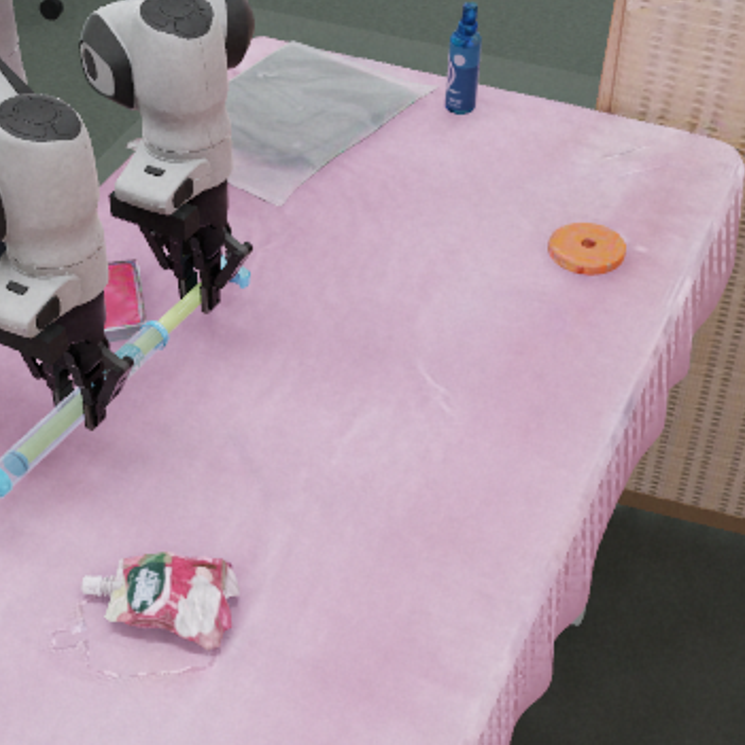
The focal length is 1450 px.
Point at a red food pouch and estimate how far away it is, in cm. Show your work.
Location: (141, 601)
Opposite edges: (116, 575), (228, 608)
Size in the image = sqrt((228 - 116)^2 + (608 - 575)^2) = 117 px
True size: about 11.2 cm
Depth = focal length * true size / size in the image = 1450 * 11.2 / 117 = 138.8 cm
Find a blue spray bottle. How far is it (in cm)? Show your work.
Location: (465, 64)
Opposite edges: (459, 114), (467, 25)
Size in the image = sqrt((467 - 459)^2 + (114 - 25)^2) = 89 px
True size: about 12.0 cm
Depth = focal length * true size / size in the image = 1450 * 12.0 / 89 = 195.5 cm
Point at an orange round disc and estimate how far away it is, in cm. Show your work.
Location: (569, 240)
Opposite edges: (547, 249), (626, 249)
Size in the image = 626 - 547 = 79 px
True size: about 9.0 cm
Depth = focal length * true size / size in the image = 1450 * 9.0 / 79 = 165.2 cm
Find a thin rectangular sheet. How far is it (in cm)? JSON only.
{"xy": [308, 92], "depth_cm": 194.9}
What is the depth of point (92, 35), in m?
1.413
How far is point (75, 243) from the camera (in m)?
1.259
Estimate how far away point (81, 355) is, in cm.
136.2
